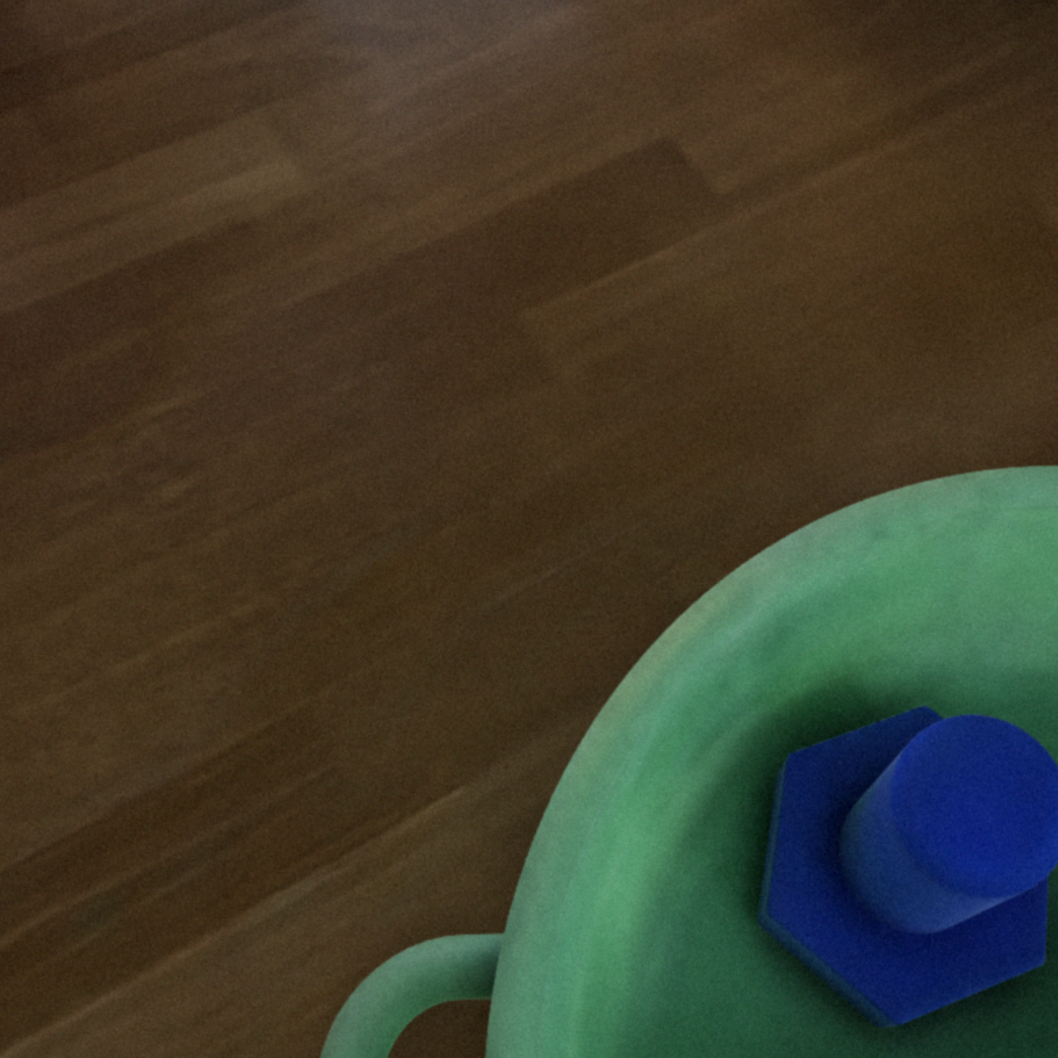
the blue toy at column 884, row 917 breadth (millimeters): 44
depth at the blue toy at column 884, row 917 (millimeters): 172
